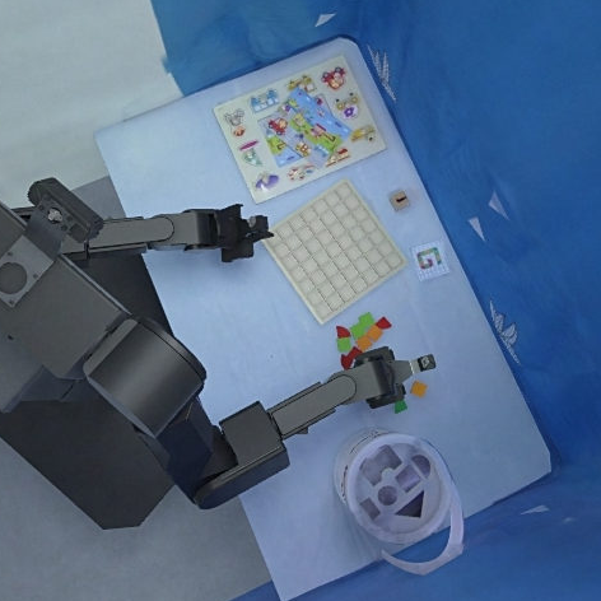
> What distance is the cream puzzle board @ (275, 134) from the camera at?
~1.72 m.
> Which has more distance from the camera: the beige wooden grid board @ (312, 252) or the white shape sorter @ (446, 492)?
The beige wooden grid board.
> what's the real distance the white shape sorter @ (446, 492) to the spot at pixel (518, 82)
~0.70 m.
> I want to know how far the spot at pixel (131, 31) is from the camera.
~1.36 m.
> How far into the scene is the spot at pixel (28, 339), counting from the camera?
~1.04 m.
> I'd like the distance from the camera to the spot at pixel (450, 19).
~1.21 m.
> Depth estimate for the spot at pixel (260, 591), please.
~1.89 m.
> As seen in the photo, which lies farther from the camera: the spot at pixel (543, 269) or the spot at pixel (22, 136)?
The spot at pixel (22, 136).
